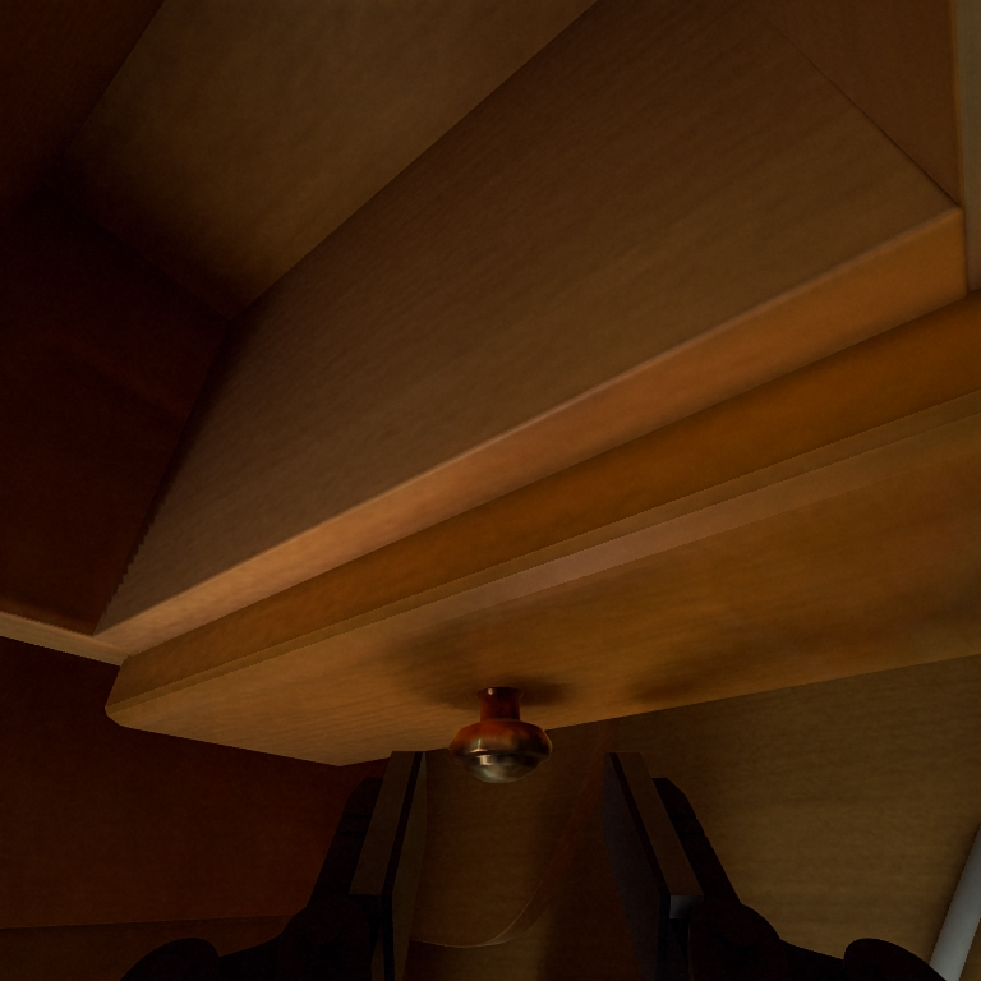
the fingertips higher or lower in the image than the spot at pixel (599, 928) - Higher
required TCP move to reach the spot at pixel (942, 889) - Right by 161mm, down by 94mm, forward by 72mm
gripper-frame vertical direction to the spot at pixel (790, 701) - Down
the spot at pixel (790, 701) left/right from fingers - Right by 136mm
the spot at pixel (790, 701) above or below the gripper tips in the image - Above
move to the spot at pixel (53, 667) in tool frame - Left by 186mm, down by 26mm, forward by 109mm
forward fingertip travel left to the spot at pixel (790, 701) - 135mm
